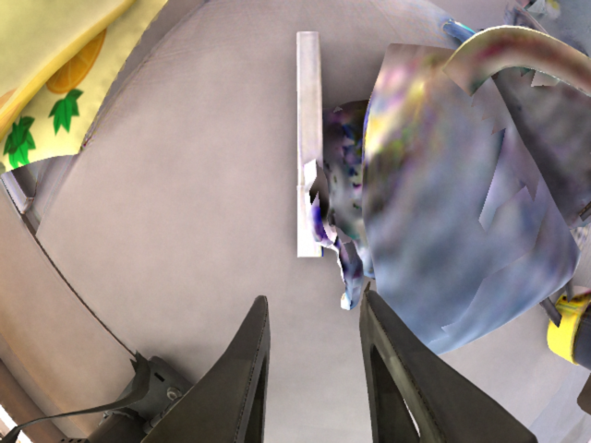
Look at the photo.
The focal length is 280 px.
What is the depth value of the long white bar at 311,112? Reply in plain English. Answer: It's roughly 6.8 inches from the lens.
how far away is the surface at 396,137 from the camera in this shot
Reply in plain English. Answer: It's about 5.2 inches away.
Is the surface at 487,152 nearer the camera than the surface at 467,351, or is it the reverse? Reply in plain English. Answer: It looks like the surface at 487,152 is nearer.
